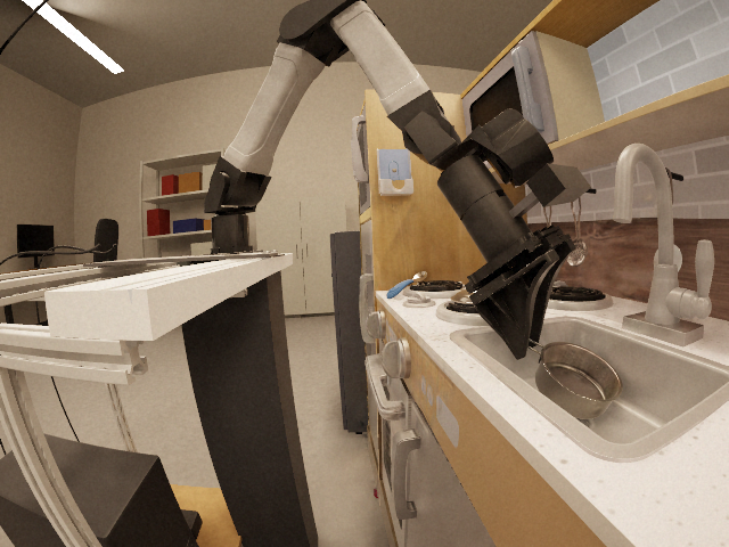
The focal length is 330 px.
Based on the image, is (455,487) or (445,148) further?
(445,148)

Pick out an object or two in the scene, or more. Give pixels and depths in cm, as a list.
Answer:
- hanging skimmer [582,259]: 47.7 cm
- tap lever [704,246]: 19.0 cm
- silver metal pot [560,362]: 31.8 cm
- tap spout [658,169]: 23.0 cm
- control knob [390,362]: 43.3 cm

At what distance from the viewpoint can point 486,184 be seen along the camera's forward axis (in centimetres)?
30.4

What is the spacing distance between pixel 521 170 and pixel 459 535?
352 millimetres

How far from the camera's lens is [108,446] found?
0.914 m

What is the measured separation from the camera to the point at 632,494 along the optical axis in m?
0.083

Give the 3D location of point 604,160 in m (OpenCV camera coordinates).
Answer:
(0.394, -0.186, 0.423)

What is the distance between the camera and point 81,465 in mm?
254

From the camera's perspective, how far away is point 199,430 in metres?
1.150

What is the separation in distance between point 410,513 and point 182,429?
1171 mm

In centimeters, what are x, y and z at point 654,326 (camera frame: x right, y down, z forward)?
(29.9, 5.5, 24.6)

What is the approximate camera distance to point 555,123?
1.286 ft

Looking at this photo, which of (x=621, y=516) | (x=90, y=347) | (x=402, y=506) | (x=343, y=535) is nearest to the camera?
(x=621, y=516)

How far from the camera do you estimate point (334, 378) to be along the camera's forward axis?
5.657 ft

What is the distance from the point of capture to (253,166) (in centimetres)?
45.0

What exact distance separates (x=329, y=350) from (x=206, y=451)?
1.271m

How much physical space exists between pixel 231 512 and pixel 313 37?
792 mm
